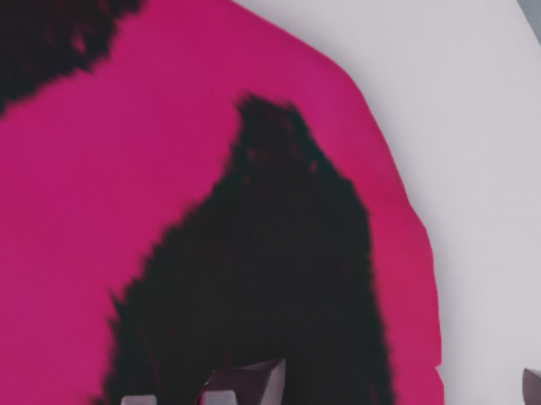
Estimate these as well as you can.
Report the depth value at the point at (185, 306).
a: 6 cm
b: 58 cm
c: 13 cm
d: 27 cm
d

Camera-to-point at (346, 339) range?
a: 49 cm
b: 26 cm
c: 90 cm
b

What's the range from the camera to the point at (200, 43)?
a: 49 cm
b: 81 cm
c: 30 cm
c

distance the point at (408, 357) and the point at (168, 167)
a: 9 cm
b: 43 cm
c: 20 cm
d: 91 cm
a

